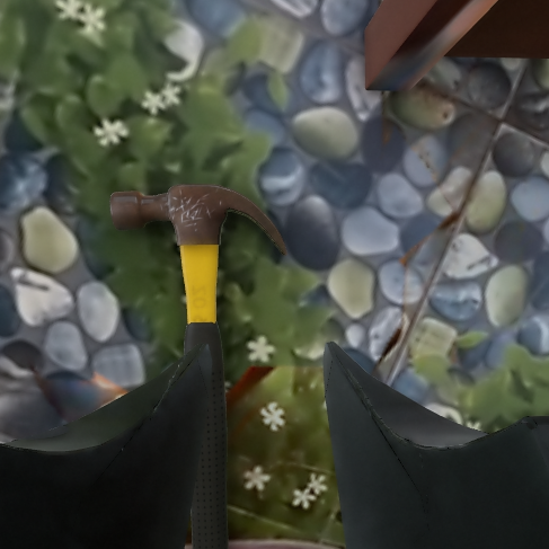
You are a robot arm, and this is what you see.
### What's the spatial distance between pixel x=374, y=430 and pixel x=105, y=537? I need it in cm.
4.8

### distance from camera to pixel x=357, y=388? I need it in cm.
9.8

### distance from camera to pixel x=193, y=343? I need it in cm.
33.8

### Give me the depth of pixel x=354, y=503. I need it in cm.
10.0

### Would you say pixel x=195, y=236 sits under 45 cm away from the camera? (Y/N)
Y

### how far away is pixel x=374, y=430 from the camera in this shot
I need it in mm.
80

